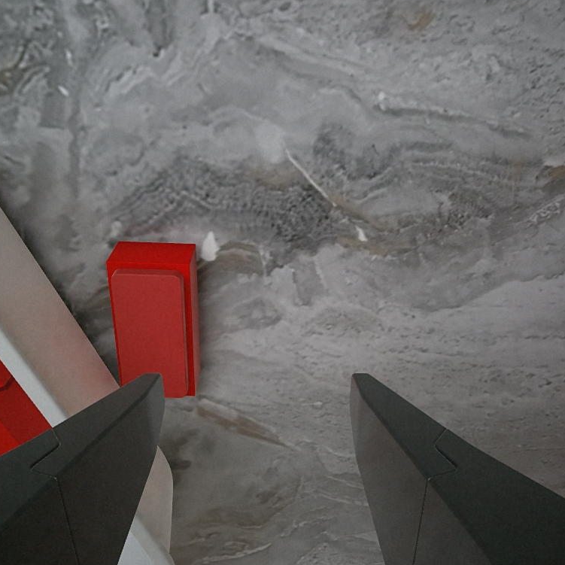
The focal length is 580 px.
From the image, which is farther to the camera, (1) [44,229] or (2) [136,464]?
(1) [44,229]

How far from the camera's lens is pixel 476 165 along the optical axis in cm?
22.1

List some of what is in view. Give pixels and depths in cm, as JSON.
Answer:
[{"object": "red rectangular block", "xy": [142, 341], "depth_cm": 23.1}]

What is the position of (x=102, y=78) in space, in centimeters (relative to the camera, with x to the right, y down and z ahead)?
(-6.4, -7.2, 20.6)

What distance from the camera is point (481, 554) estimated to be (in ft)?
0.23

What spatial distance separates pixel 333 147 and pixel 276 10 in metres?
0.05

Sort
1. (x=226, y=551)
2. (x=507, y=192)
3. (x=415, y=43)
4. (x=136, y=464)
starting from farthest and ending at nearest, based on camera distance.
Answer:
(x=226, y=551)
(x=507, y=192)
(x=415, y=43)
(x=136, y=464)

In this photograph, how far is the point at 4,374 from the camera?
240mm

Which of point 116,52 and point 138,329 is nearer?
point 116,52

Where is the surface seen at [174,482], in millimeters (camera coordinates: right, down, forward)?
(-56, 104, 301)

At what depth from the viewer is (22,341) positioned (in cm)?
19.6

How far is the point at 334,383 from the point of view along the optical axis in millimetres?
270

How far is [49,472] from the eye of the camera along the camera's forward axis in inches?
3.45

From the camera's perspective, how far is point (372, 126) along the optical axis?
0.21 m

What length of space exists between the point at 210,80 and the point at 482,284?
0.453 ft

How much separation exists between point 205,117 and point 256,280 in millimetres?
70

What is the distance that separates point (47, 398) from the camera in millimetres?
190

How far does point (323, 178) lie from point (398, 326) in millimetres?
76
